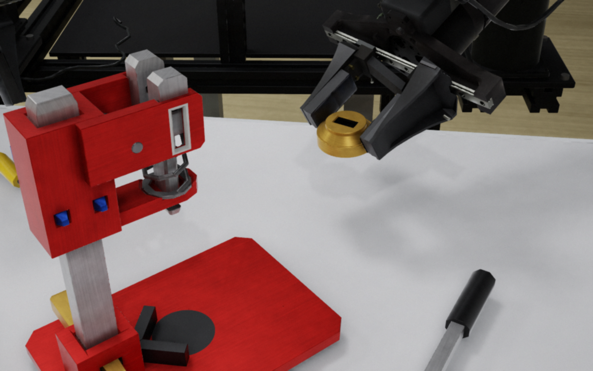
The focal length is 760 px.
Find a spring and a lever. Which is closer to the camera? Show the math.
Spring: pixel (185, 187), depth ≈ 41.4 cm
Lever: pixel (461, 323), depth ≈ 48.4 cm
Comparison: 41.4 < 48.4
Closer: spring
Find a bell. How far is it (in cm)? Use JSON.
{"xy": [332, 137], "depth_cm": 54.6}
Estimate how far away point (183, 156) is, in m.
0.41
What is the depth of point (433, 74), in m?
0.52
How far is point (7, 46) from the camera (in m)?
0.62
